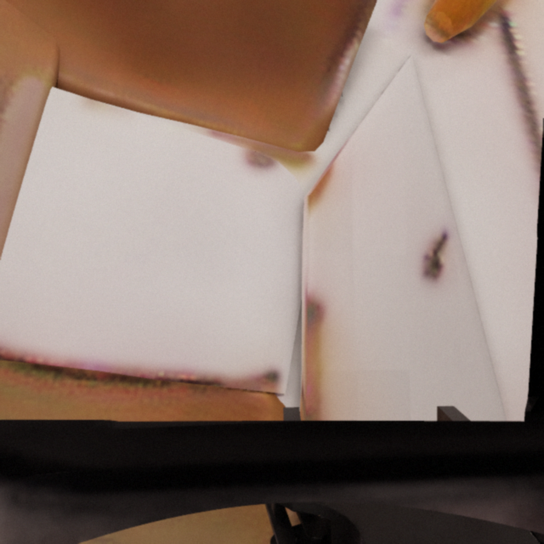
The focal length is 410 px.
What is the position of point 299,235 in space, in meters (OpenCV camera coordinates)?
(0.023, -0.031, 0.348)

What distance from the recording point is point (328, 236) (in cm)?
34.1

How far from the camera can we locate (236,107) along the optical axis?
349 mm

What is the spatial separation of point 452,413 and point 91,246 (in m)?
0.261

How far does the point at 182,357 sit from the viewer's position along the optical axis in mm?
311

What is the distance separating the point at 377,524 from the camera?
0.108 metres

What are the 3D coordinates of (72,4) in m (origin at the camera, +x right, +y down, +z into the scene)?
(-0.158, -0.211, 0.328)

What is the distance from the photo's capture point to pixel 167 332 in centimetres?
31.1

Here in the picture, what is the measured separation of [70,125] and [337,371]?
0.280 m

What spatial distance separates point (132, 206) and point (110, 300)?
0.241 feet

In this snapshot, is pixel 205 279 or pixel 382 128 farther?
pixel 382 128

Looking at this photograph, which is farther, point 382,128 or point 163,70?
point 382,128

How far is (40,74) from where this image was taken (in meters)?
0.319

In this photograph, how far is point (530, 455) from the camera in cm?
1.7

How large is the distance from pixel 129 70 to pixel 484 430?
0.383m

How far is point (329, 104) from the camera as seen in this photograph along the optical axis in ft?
1.170

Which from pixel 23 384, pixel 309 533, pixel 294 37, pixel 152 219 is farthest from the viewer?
pixel 294 37
